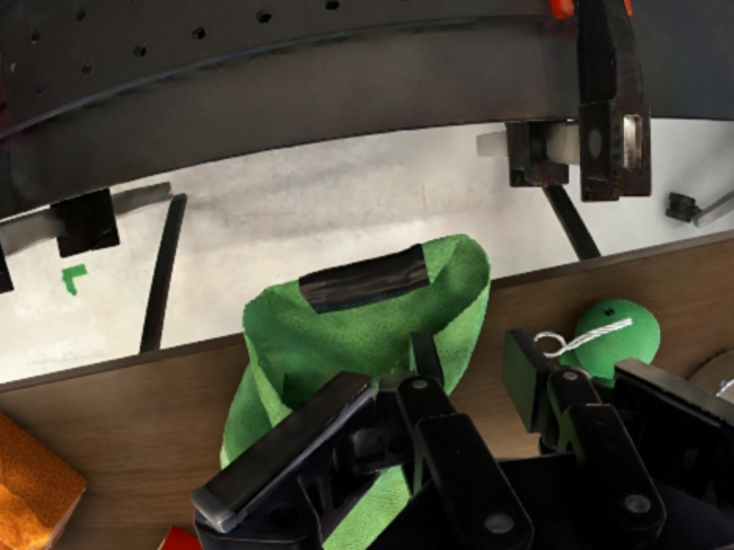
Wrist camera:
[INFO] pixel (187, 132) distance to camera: 17.9 cm
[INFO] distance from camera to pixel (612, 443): 8.4 cm
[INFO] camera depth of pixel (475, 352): 20.9 cm
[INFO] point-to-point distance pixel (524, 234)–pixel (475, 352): 76.0 cm
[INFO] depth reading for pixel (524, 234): 91.3 cm
